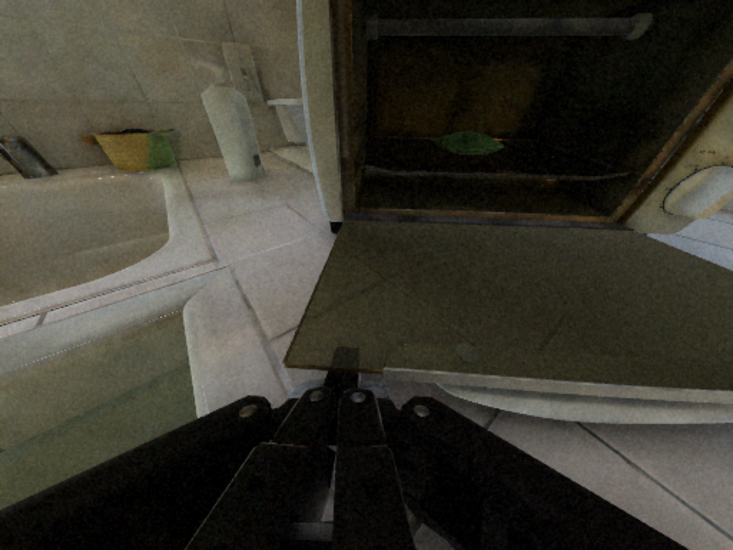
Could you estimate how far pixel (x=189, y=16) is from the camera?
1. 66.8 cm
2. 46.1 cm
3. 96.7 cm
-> 2.
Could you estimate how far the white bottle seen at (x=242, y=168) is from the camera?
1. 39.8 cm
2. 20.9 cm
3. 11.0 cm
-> 1.
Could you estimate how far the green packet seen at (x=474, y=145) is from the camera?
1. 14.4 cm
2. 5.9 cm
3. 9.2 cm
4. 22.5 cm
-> 4.
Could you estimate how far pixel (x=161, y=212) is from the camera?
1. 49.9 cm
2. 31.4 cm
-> 1.
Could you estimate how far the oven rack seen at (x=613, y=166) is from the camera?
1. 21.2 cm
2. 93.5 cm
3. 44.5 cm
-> 1.
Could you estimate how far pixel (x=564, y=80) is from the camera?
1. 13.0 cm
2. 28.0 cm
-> 2.
